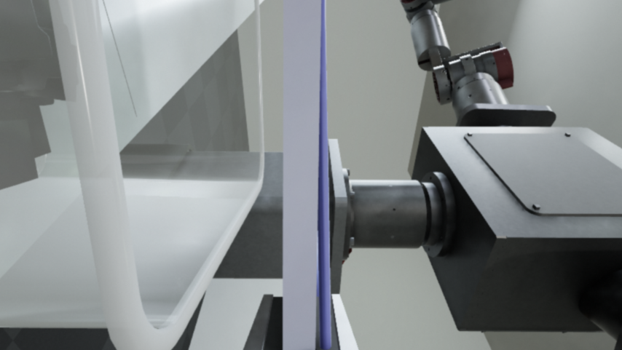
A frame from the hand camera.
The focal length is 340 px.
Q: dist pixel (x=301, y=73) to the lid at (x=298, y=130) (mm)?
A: 18mm
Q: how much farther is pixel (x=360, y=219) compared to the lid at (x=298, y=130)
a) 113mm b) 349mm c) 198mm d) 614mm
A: b
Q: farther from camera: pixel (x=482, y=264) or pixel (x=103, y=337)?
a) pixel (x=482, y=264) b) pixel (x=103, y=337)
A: b
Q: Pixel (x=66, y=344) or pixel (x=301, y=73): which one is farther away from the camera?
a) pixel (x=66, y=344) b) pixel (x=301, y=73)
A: a
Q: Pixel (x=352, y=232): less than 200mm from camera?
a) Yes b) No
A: b
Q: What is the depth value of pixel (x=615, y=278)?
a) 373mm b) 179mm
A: a
